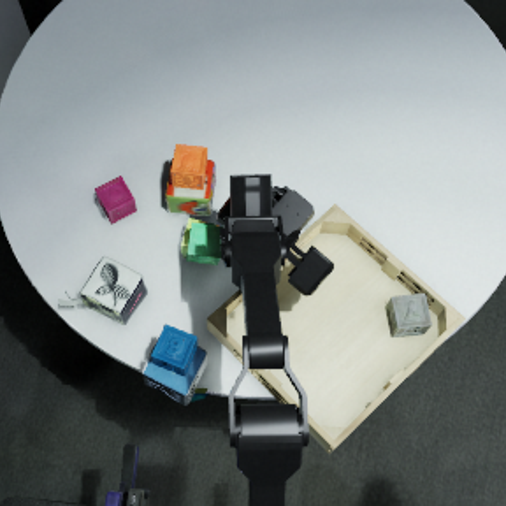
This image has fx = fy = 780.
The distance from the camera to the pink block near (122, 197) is 1.36 meters.
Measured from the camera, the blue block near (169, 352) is 1.16 meters away.
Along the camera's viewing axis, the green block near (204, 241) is 1.26 meters out.
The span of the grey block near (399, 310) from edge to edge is 0.07 meters.
